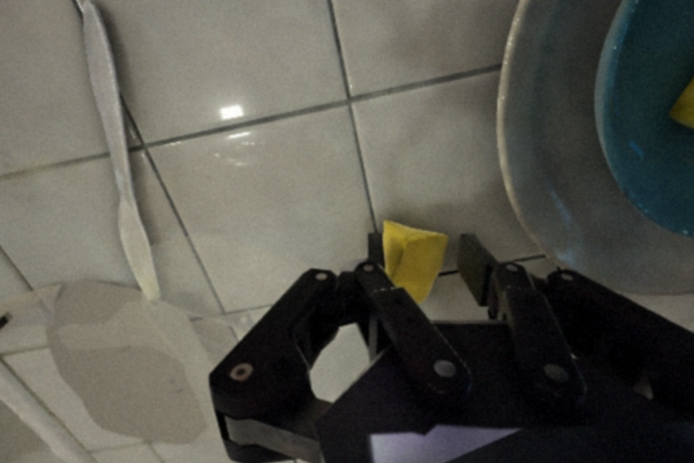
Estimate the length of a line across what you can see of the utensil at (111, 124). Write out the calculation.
Physical span ≈ 15.6 cm
Opposite edges: (87, 0), (147, 302)
Span in pixels = √((147 - 87)² + (302 - 0)²) = 308 px
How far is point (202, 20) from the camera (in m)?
0.139
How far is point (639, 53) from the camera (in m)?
0.139
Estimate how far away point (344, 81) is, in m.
0.151
